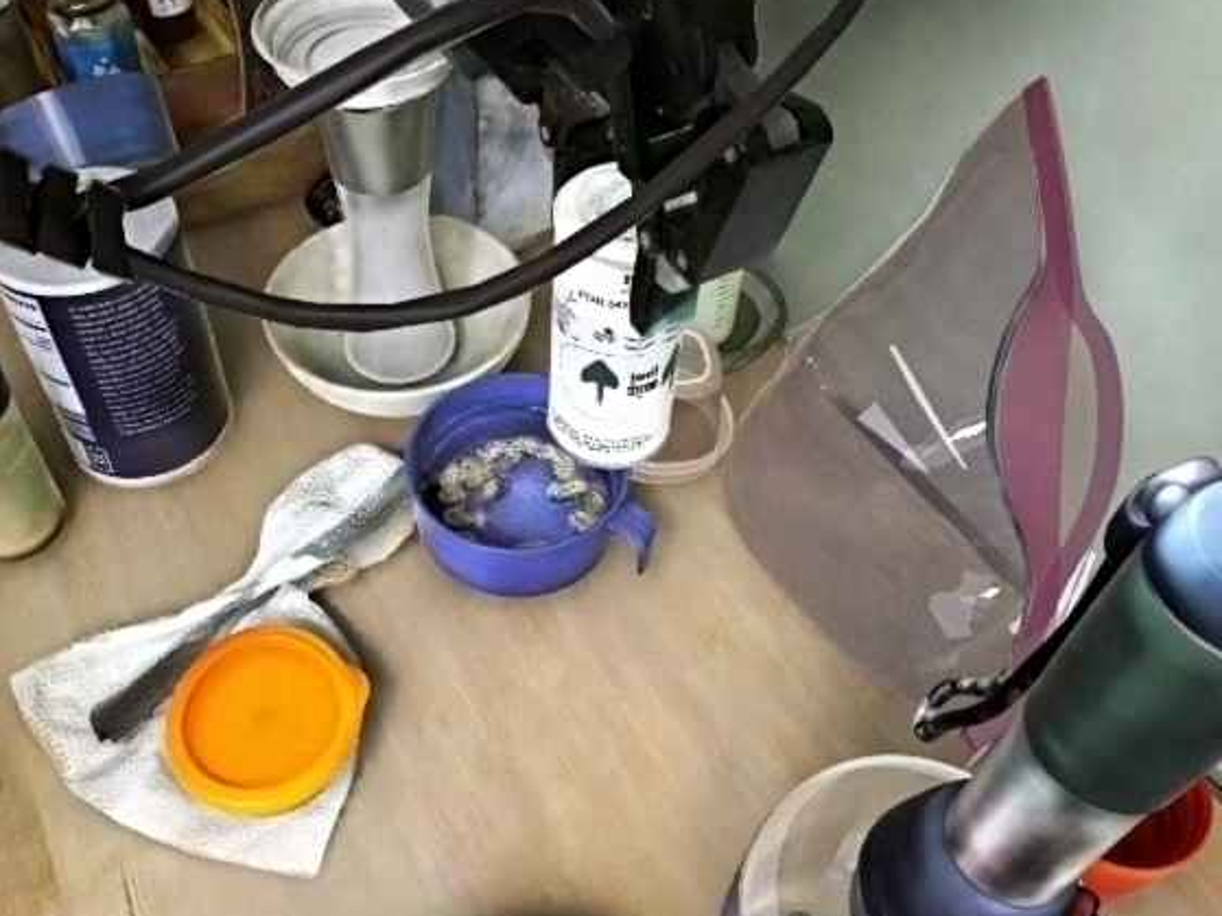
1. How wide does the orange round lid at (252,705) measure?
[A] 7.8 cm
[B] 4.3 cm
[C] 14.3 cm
A
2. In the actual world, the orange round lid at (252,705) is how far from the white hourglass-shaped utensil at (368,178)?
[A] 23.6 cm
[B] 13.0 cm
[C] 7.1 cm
A
